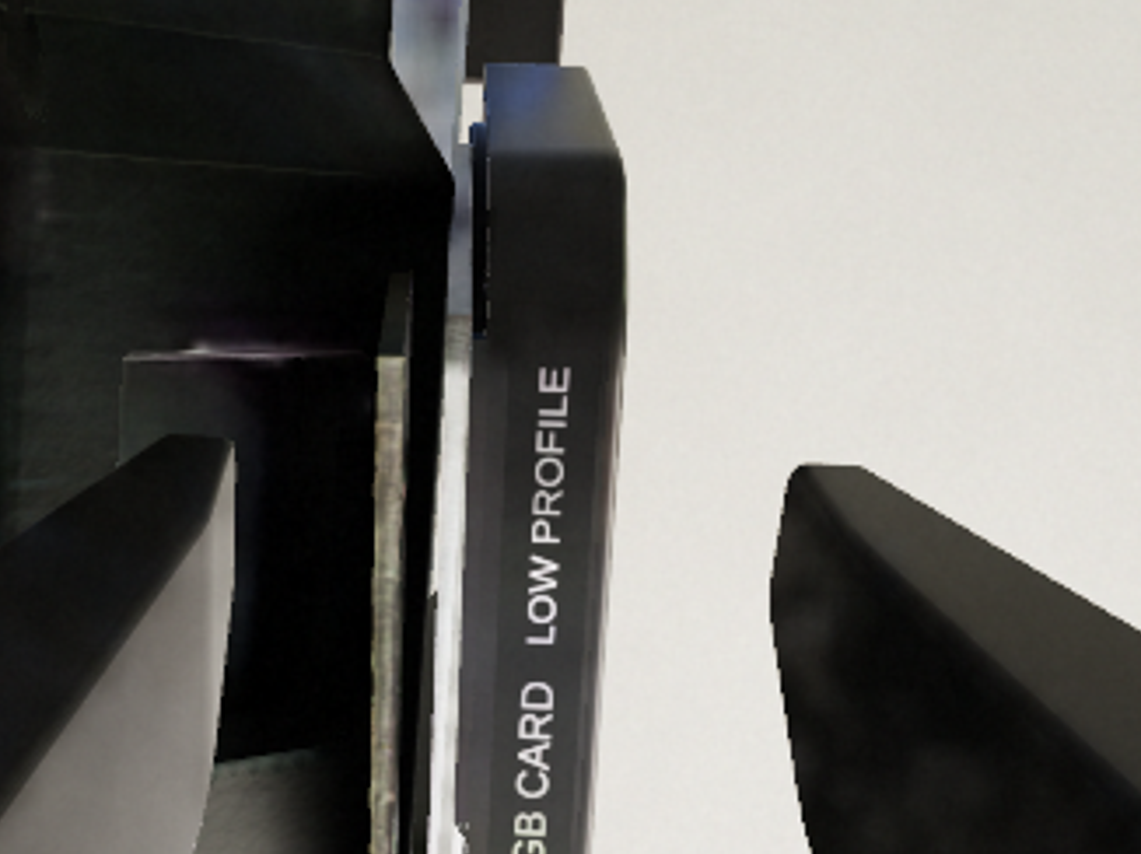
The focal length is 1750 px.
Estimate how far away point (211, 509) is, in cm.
9.2
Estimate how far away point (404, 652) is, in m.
0.134
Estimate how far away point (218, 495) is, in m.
0.095
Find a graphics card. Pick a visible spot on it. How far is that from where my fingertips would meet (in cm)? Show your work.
Where the fingertips would meet: pixel (505, 530), depth ≈ 10.8 cm
Graphics card: pixel (491, 799), depth ≈ 12.3 cm
Forward = object depth − fingertip depth = 12.3 − 10.8 = 1.5 cm
Right of the fingertips ≈ 0.0 cm
Down from the fingertips ≈ 2.0 cm
Total distance = √(forward² + right² + down²) = √(1.5² + 0.0² + 2.0²) = 2.5 cm
